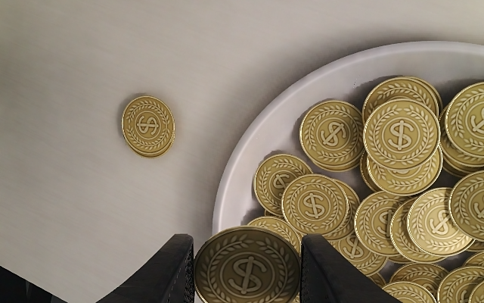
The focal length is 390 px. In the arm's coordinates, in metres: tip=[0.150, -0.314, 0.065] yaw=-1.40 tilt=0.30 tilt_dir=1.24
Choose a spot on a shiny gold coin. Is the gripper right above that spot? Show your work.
Shiny gold coin: pixel (426, 209)
Spot straight below the gripper: (289, 188)
Gap right in the picture ≈ 0.067 m
Gap up in the picture ≈ -0.005 m
Picture right, in the arm's axes = (cos(yaw), sin(yaw)) = (cos(-1.40), sin(-1.40)) = (0.170, -0.985)
Picture up, in the arm's axes = (-sin(yaw), cos(yaw)) = (0.985, 0.170)
Move = gap right × picture right + gap up × picture up = 0.067 × (0.170, -0.985) + (-0.005) × (0.985, 0.170) = (0.006, -0.067) m
Target = tip + move = (0.150, -0.314) + (0.006, -0.067) = (0.156, -0.381) m
Length of the move = √(0.006² + (-0.067)²) = 0.067 m
Lined up (within 0.02 m)? 0.067 ≥ 0.02, so no
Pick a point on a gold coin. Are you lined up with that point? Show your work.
Gold coin: pixel (150, 123)
Spot straight below the gripper: (289, 188)
Gap right in the picture ≈ -0.083 m
Gap up in the picture ≈ 0.033 m
Picture right, in the arm's axes = (cos(yaw), sin(yaw)) = (cos(-1.40), sin(-1.40)) = (0.170, -0.985)
Picture up, in the arm's axes = (-sin(yaw), cos(yaw)) = (0.985, 0.170)
Move = gap right × picture right + gap up × picture up = -0.083 × (0.170, -0.985) + 0.033 × (0.985, 0.170) = (0.018, 0.087) m
Target = tip + move = (0.150, -0.314) + (0.018, 0.087) = (0.168, -0.227) m
Length of the move = √(0.018² + 0.087²) = 0.089 m
Lined up (within 0.02 m)? 0.089 ≥ 0.02, so no
